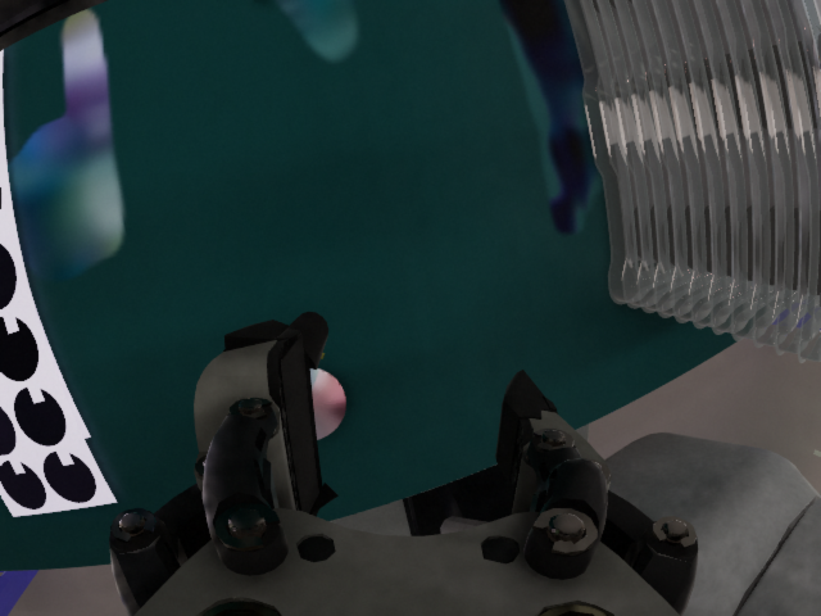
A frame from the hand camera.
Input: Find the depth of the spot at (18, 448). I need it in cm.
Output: 17
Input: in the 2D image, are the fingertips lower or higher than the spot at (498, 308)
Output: lower
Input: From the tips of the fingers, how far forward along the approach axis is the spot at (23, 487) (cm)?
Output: 1
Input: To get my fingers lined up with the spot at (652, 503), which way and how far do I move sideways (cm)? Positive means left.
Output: -18
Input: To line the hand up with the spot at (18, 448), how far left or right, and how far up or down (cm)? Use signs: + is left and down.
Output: [24, 6]
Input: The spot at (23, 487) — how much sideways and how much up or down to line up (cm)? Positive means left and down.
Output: [25, 9]
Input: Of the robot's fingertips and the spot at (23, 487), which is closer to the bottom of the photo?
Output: the spot at (23, 487)
